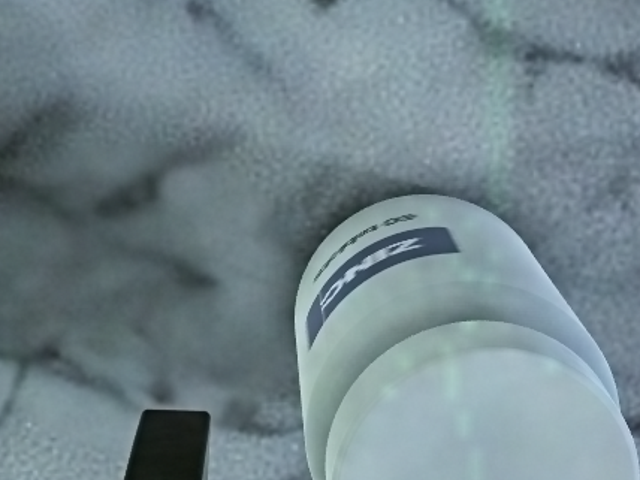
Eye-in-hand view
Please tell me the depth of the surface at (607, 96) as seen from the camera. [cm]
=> Around 31.7cm.
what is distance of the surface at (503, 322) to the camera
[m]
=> Around 0.240m.
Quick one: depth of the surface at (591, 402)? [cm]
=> Around 22.9cm.
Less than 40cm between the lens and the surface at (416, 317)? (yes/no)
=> Yes.
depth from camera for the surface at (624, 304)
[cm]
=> Around 32.8cm.
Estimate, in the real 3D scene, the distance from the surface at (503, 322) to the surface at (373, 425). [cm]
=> Around 2.7cm.
